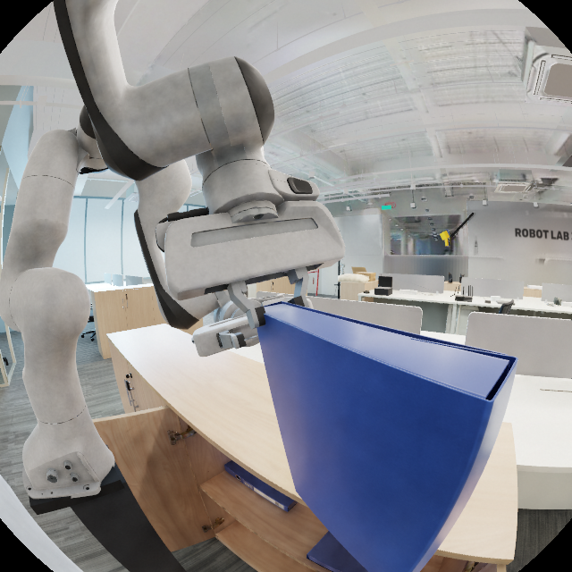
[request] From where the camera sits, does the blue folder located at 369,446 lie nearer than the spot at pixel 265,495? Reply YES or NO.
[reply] YES.
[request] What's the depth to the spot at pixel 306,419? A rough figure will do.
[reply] Approx. 21cm.
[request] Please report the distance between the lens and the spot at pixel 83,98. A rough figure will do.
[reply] Approx. 12cm.
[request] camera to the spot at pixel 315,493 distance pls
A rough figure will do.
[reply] Approx. 23cm.
